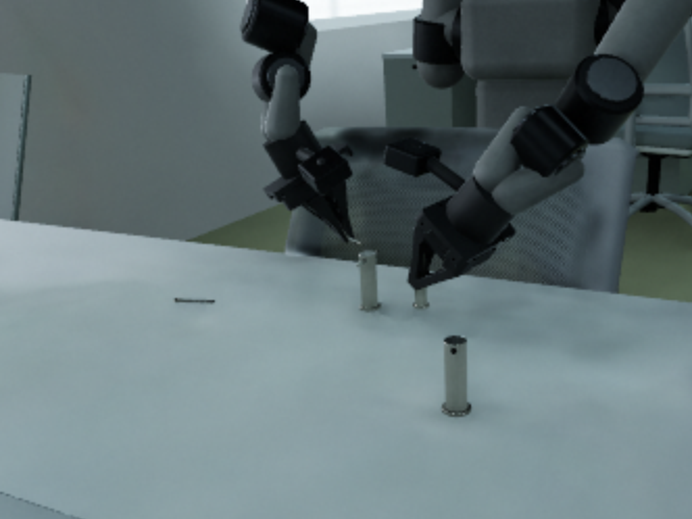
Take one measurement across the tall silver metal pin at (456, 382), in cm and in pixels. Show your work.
True span ≈ 6.8 cm
Edges: (456, 336), (456, 416)
Apparent span = 416 − 336 = 80 px
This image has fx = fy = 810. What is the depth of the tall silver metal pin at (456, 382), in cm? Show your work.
Distance = focal length × true span / apparent span = 810 × 6.8 / 80 = 68.8 cm
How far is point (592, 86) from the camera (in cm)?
69.9
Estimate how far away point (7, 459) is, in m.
0.642
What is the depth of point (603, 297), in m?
0.897
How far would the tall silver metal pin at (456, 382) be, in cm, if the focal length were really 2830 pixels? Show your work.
Distance = focal length × true span / apparent span = 2830 × 6.8 / 80 = 240.6 cm
